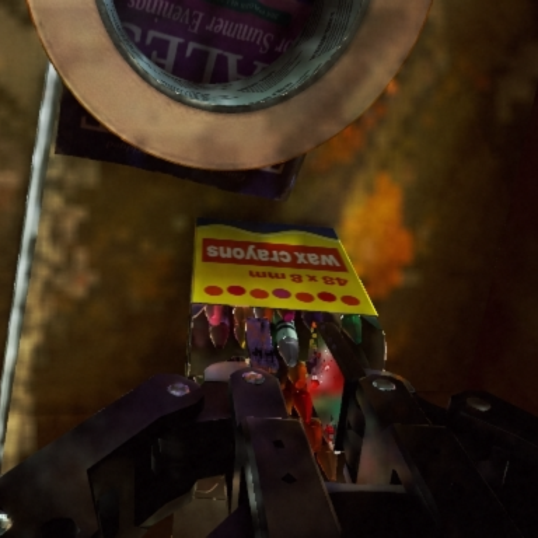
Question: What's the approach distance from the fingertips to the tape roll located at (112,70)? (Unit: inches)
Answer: 0.7 in.

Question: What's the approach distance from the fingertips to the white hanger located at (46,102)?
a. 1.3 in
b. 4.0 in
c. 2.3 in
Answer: b

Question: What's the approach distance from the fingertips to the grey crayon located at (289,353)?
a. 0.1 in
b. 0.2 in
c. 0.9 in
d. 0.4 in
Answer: c

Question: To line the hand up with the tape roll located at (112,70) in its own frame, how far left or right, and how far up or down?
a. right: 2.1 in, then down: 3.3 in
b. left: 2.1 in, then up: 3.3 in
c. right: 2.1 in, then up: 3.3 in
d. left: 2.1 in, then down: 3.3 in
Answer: b

